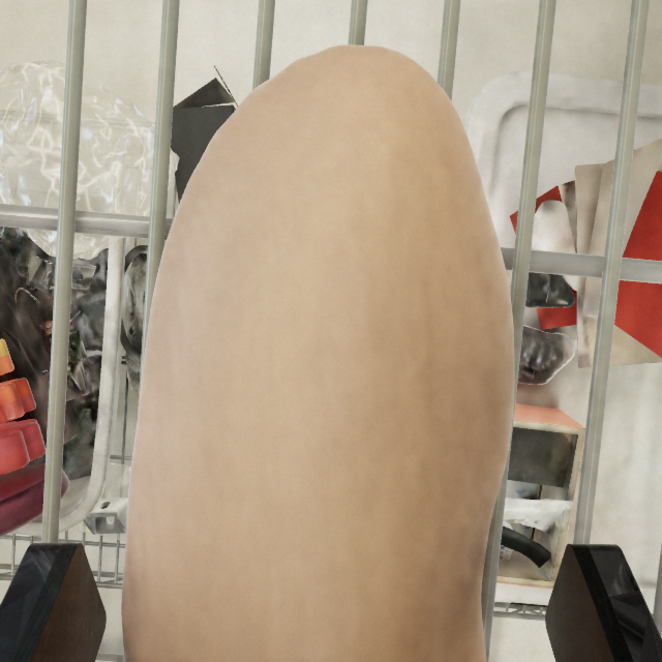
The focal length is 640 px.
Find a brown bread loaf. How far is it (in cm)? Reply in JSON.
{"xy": [364, 236], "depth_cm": 8.6}
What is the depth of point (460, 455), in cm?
9.5
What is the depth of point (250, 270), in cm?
8.7
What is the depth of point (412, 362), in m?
0.089
